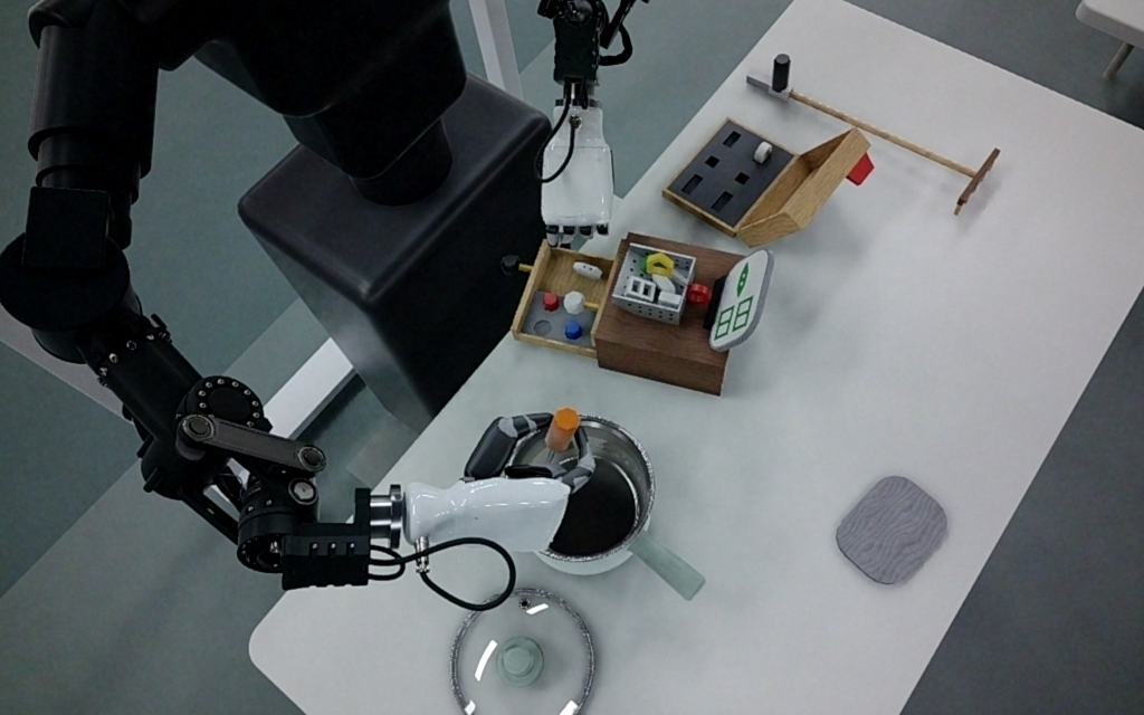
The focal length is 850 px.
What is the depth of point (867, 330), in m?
1.04
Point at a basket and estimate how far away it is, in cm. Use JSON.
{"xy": [682, 272], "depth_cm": 98.4}
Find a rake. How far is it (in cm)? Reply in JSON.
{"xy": [782, 85], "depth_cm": 117.3}
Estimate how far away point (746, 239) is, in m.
1.09
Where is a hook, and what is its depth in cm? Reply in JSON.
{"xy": [569, 417], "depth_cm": 72.5}
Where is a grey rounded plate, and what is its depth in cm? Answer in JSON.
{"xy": [898, 528], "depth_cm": 92.5}
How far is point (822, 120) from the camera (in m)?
1.18
